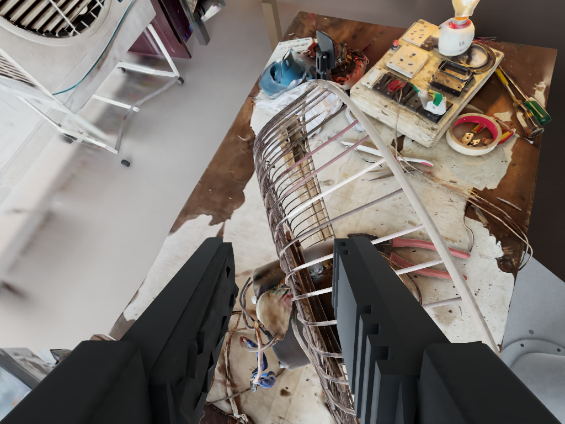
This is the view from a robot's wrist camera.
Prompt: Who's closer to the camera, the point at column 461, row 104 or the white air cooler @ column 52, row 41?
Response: The point at column 461, row 104

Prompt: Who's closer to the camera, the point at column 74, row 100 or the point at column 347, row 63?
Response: The point at column 347, row 63

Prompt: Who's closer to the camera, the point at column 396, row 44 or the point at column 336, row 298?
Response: The point at column 336, row 298

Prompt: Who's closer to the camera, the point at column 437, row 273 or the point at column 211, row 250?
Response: The point at column 211, row 250

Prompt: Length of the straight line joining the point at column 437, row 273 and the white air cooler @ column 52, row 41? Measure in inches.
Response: 57.7 inches

